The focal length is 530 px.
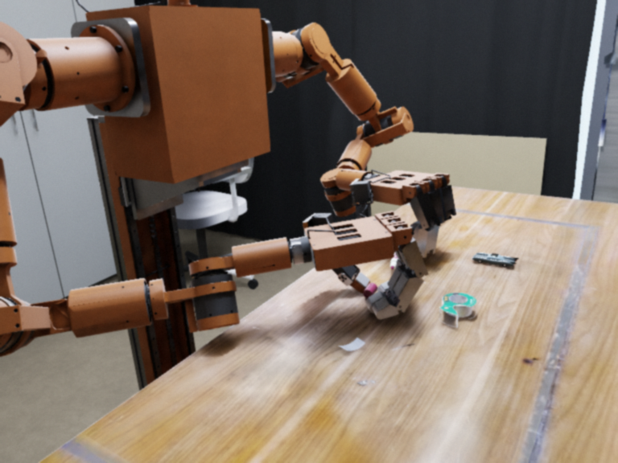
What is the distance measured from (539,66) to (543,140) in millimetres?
334

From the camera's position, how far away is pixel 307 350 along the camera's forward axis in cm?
79.1

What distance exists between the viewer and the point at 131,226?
46.24 inches

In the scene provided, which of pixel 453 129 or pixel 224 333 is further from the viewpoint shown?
pixel 453 129

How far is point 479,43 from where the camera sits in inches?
97.67

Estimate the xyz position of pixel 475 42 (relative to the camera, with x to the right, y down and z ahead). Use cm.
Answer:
(79.0, -90.1, 249.7)

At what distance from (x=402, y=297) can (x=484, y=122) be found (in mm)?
1978

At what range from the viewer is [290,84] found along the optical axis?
1.408 m

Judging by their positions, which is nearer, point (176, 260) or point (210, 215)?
point (176, 260)

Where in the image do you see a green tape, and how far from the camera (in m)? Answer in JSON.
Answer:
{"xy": [457, 302], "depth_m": 0.887}

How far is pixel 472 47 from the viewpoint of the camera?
8.241 feet

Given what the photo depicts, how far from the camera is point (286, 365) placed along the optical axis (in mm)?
757

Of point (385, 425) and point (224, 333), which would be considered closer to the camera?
point (385, 425)

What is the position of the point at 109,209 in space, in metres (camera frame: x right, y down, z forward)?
(-0.474, -0.052, 1.246)

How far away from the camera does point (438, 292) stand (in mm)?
946

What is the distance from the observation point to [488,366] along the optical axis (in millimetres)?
731

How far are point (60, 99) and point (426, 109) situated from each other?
222.0 centimetres

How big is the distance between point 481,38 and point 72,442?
7.973 feet
